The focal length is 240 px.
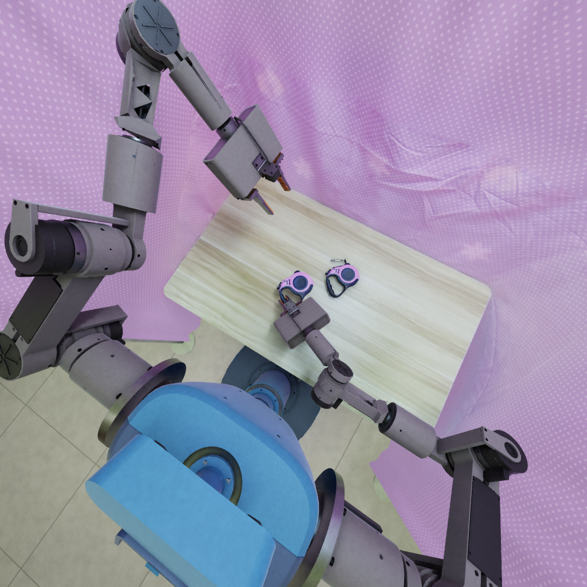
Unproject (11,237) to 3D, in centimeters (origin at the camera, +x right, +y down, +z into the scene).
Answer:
(-32.2, -6.4, 27.0)

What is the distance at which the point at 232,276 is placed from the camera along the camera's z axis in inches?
33.81

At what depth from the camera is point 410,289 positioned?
831mm

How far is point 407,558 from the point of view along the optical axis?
1.244 feet

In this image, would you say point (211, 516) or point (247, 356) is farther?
point (247, 356)

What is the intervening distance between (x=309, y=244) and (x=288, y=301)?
303mm

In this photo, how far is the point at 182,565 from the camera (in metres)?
0.167

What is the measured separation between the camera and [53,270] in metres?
0.287

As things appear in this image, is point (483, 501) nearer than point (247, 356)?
Yes

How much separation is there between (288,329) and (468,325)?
0.624 m

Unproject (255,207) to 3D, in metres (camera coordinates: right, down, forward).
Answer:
(-0.148, -0.335, 0.919)

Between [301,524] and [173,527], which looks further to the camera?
[301,524]

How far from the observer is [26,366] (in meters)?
0.379

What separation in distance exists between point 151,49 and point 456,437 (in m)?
0.814

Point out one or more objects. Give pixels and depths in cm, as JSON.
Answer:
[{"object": "pink retractable leash", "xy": [298, 284], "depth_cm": 74.9}]

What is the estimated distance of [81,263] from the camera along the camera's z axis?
0.305 metres

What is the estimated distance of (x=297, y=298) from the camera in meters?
0.834

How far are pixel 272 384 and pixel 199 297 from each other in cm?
41.8
